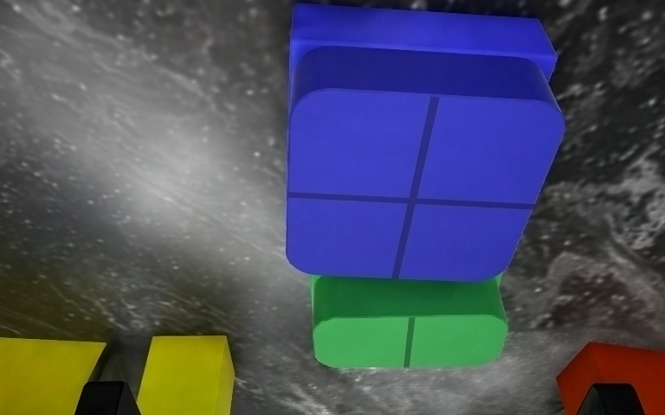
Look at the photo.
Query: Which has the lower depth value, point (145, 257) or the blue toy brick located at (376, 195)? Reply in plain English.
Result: Between the blue toy brick located at (376, 195) and point (145, 257), the nearer to the camera turns out to be the blue toy brick located at (376, 195).
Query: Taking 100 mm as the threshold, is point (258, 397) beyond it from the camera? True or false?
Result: True
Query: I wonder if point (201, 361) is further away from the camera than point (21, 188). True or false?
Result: True
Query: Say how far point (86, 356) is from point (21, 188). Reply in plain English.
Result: The distance of point (86, 356) from point (21, 188) is about 87 mm.
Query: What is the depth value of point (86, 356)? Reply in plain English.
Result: The camera depth at point (86, 356) is 250 mm.
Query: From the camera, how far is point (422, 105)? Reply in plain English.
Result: Point (422, 105) has a depth from the camera of 129 mm.
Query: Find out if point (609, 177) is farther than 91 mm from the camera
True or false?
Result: True
